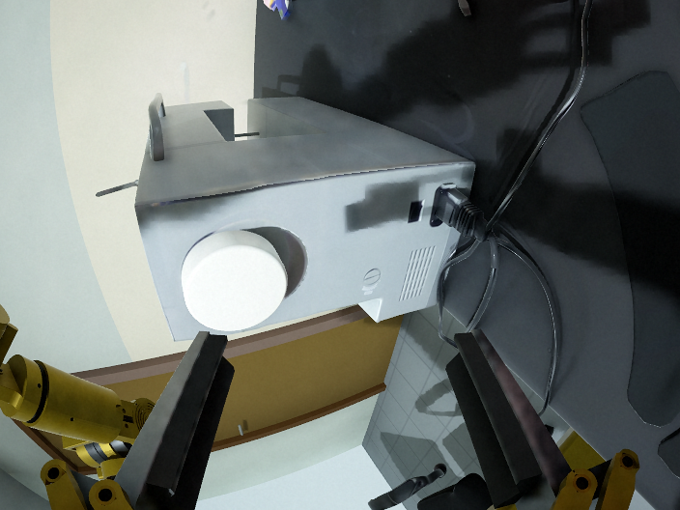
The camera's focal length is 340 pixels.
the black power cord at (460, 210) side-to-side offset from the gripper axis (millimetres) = right by 103
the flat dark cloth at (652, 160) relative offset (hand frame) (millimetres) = right by 200, up by 83, forward by 30
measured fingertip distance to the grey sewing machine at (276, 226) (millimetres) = 102
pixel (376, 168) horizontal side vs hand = right
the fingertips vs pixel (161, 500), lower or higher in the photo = higher
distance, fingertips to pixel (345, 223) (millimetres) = 118
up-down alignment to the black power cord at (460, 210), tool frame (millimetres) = up by 13
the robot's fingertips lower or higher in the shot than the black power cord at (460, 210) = lower
